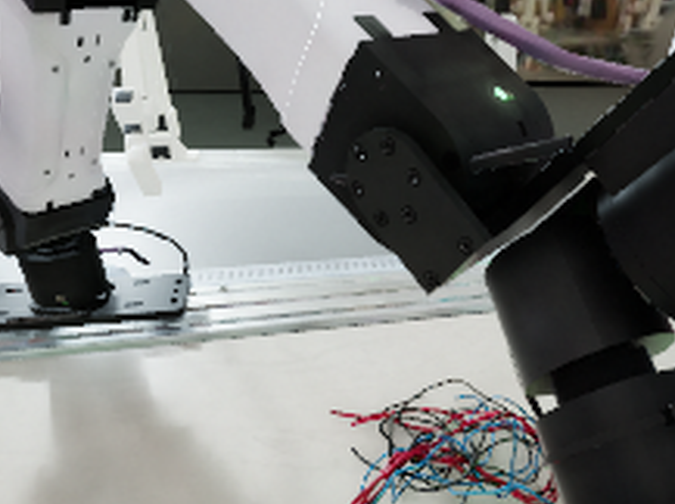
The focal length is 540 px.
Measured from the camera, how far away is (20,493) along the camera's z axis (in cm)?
41.3

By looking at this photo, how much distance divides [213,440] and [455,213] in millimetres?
337

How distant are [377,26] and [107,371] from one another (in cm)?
43.3

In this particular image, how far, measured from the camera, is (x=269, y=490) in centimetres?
38.8

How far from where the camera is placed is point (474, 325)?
543 mm

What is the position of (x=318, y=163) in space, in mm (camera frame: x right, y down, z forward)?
(-2, -32, 214)

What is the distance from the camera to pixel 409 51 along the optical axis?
0.185 meters

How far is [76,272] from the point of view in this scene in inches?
21.77

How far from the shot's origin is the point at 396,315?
57.8 centimetres

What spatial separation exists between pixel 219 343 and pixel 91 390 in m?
0.106

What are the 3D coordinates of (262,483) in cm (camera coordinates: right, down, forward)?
(-4.4, 16.5, 39.3)

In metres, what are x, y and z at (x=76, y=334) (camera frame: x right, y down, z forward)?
(-0.230, 0.083, 0.584)

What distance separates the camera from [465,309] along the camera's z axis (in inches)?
22.89

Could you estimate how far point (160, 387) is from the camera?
0.499m

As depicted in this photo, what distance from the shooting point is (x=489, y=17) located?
0.204 meters
